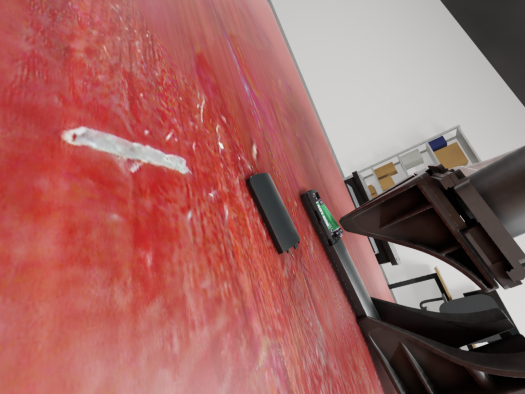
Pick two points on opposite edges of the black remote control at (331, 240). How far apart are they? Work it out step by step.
Actual span ≈ 12.7 cm
Edge pixels: (307, 190), (367, 315)
Span in the image = sqrt((367 - 307)^2 + (315 - 190)^2) = 139 px
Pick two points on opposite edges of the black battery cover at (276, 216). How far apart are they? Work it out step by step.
Actual span ≈ 5.5 cm
Edge pixels: (256, 174), (290, 247)
Span in the image = sqrt((290 - 256)^2 + (247 - 174)^2) = 81 px
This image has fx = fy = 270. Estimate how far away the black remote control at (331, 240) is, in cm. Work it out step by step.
Depth = focal length * actual span / span in the image = 270 * 12.7 / 139 = 24.7 cm
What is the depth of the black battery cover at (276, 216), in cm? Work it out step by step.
Depth = focal length * actual span / span in the image = 270 * 5.5 / 81 = 18.3 cm
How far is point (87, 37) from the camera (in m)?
0.119
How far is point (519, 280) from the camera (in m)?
0.184
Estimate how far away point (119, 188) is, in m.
0.100
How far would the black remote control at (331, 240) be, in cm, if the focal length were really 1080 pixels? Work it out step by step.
Depth = focal length * actual span / span in the image = 1080 * 12.7 / 139 = 98.7 cm
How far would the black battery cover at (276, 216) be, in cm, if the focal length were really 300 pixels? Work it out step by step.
Depth = focal length * actual span / span in the image = 300 * 5.5 / 81 = 20.4 cm
